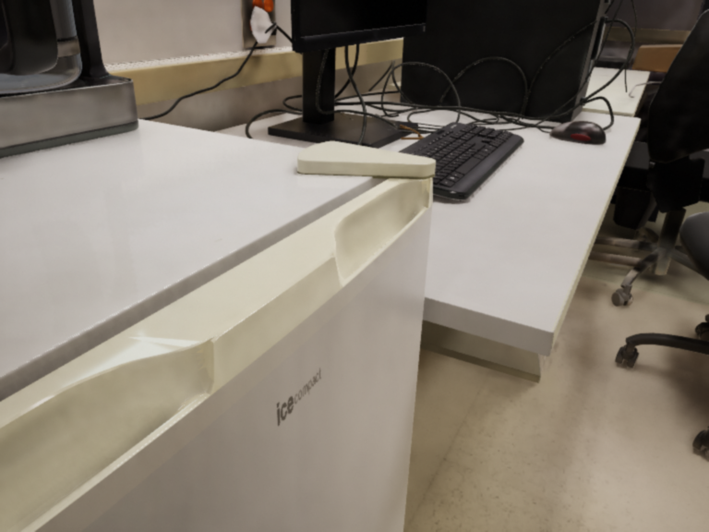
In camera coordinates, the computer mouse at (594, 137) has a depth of 116.1 cm.
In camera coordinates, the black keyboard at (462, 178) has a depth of 84.8 cm.
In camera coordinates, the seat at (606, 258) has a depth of 197.1 cm.
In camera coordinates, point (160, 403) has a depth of 22.7 cm.
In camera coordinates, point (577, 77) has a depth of 131.5 cm.
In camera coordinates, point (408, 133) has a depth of 118.1 cm.
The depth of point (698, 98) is 151.9 cm.
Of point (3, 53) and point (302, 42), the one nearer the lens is point (3, 53).
